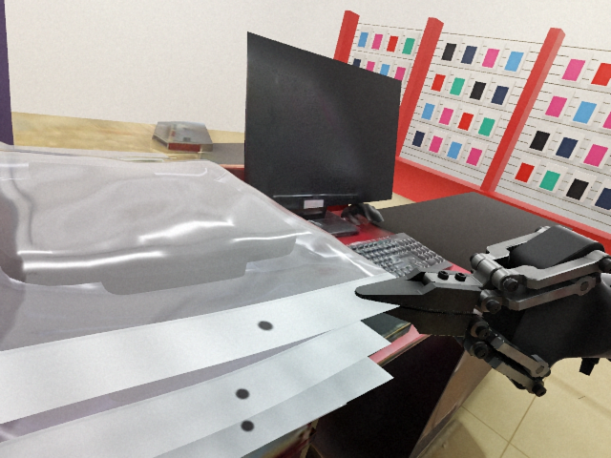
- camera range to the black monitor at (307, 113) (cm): 81.5
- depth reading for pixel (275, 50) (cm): 73.1
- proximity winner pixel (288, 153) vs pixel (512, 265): pixel (512, 265)
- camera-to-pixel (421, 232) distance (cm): 122.8
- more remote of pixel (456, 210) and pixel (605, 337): pixel (456, 210)
